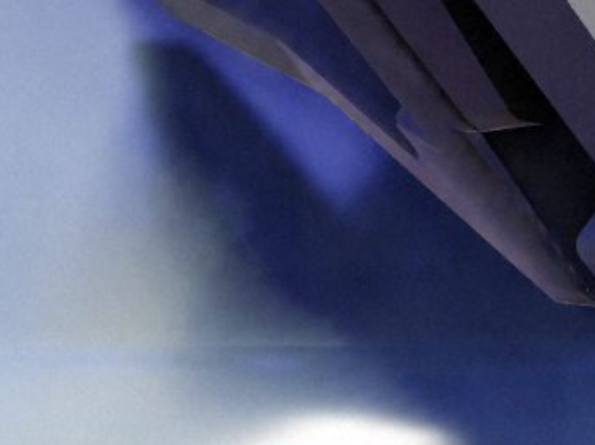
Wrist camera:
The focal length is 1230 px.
- How far back is the spot at (98, 98) relative to the spot at (425, 55), as seen by the camera?
- 3 inches
- How far back is the spot at (451, 356) relative to the spot at (539, 229), as seen by the camera?
- 2 inches
- What distance is the spot at (417, 86) from the camera at?
- 4 inches
